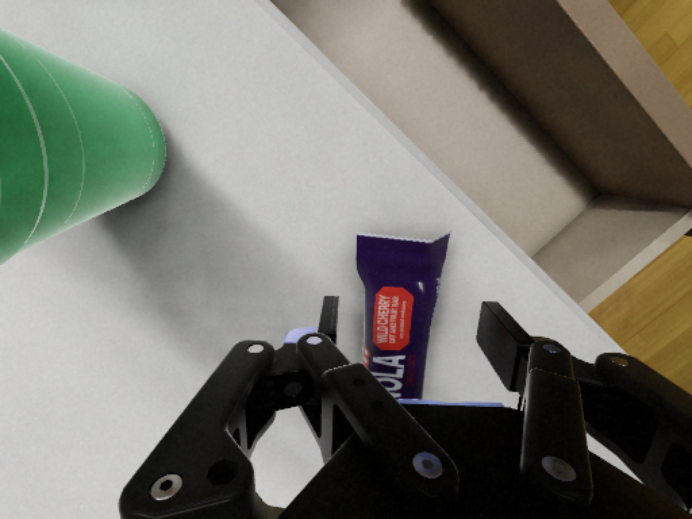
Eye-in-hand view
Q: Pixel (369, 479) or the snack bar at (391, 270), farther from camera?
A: snack bar at (391, 270)
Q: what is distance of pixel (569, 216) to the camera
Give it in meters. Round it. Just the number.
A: 0.35
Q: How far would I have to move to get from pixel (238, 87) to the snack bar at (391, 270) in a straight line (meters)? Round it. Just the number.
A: 0.12
